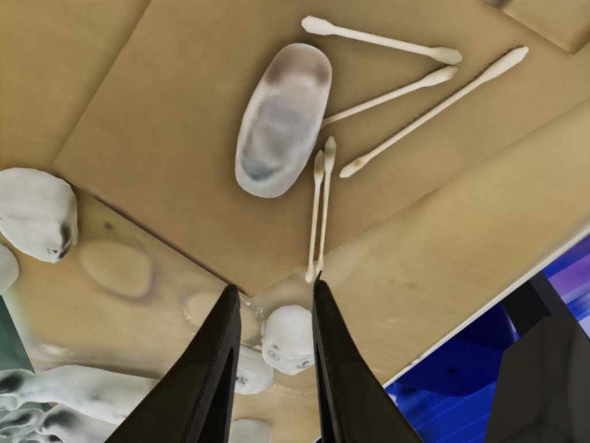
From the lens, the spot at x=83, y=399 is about 0.284 meters away.
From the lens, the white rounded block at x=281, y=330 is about 0.212 meters away.
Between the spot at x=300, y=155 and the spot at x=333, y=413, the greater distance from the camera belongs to the spot at x=300, y=155.
